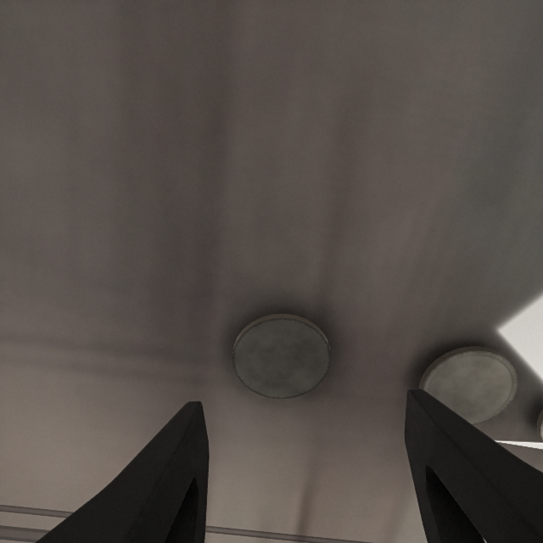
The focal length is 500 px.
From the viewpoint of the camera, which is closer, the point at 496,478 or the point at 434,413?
the point at 496,478

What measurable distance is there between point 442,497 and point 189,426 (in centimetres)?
4.7

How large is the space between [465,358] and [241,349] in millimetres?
57

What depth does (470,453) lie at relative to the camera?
0.072 m

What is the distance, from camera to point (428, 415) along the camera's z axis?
3.42 inches

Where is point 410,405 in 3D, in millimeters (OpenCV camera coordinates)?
(28, 27, 100)

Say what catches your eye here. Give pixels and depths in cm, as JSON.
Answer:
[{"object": "silver coin", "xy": [301, 357], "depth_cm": 12.6}]

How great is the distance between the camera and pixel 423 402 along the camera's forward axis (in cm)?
9.2

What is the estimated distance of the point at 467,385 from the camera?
5.10 inches

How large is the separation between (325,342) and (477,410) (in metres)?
0.047

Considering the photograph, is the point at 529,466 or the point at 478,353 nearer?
the point at 529,466

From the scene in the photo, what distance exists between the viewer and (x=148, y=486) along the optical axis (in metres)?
0.068

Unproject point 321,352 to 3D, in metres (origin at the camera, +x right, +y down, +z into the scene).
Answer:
(0.013, 0.020, 0.125)

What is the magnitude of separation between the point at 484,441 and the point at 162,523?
4.9 cm

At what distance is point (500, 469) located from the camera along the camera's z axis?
6.7cm

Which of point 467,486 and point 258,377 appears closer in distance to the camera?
point 467,486

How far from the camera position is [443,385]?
130mm

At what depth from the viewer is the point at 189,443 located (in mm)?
88
